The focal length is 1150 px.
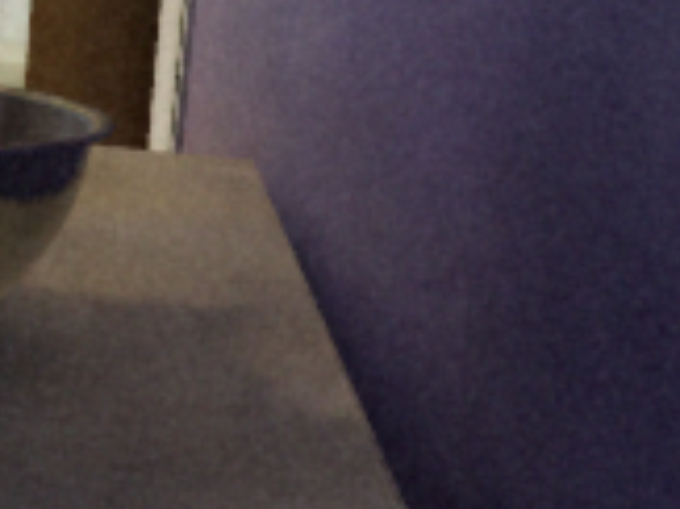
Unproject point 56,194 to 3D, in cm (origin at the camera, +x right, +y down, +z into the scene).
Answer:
(-8.7, -1.9, 34.6)

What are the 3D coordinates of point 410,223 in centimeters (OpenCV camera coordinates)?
(2.3, -1.1, 38.8)

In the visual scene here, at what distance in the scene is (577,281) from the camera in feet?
0.828

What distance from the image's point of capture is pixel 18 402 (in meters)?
0.334

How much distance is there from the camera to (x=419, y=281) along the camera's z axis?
37.4 cm

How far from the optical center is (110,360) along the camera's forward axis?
379mm

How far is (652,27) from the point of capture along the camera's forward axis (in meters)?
0.225

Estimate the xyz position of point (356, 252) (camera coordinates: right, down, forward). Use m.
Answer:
(0.006, -0.001, 0.467)

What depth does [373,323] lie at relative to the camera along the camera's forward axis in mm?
430

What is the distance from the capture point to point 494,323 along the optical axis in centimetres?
30.2

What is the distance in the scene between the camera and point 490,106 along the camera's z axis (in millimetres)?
316

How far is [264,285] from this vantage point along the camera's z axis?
0.496m
